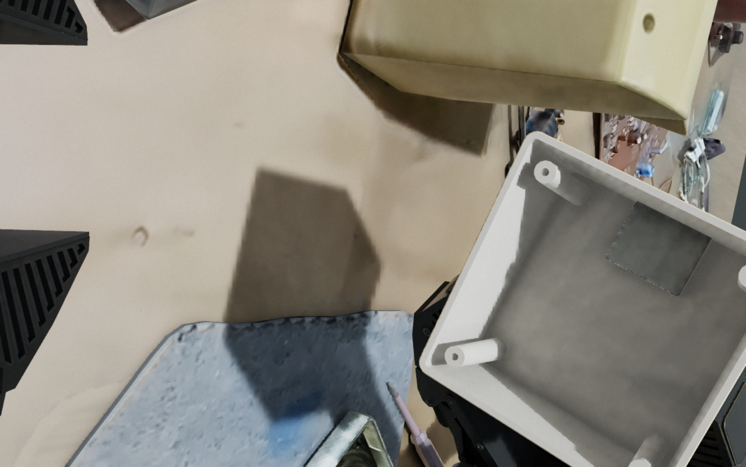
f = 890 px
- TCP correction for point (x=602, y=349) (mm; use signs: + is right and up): [+158, -81]
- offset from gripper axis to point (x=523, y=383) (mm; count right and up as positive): [+129, -97]
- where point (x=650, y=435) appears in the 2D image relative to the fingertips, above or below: below
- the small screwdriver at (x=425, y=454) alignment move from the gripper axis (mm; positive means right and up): [+89, -209]
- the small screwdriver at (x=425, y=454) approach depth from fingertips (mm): 383
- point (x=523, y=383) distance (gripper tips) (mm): 225
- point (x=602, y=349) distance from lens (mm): 348
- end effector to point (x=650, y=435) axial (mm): 135
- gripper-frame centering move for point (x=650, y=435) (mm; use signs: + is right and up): [+174, -110]
